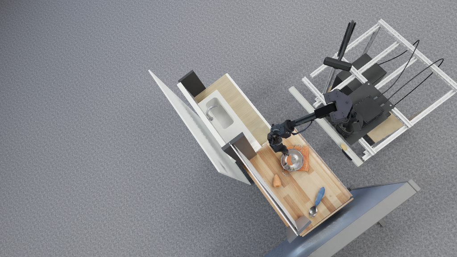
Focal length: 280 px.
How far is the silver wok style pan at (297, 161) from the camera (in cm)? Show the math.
Actual size ≈ 9.7 cm
Opposite edges: (280, 161), (303, 158)
Size in the image = √((303 - 280)² + (161 - 158)²) = 23 px
Depth = focal length × actual size / size in the image = 280 × 9.7 / 23 = 118.1 cm
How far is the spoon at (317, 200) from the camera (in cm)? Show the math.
Actual size ≈ 13.1 cm
Opposite edges: (310, 216), (324, 188)
Size in the image = √((324 - 310)² + (216 - 188)²) = 31 px
Depth = focal length × actual size / size in the image = 280 × 13.1 / 31 = 118.3 cm
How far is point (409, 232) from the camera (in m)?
1.602
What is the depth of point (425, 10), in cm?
189.5
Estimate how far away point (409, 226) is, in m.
1.609
